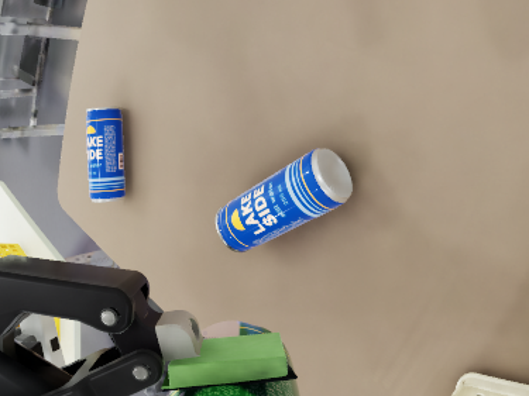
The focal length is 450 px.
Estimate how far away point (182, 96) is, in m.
0.518
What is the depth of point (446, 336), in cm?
35.2
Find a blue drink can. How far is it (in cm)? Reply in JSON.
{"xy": [319, 193], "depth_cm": 35.7}
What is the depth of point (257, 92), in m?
0.441
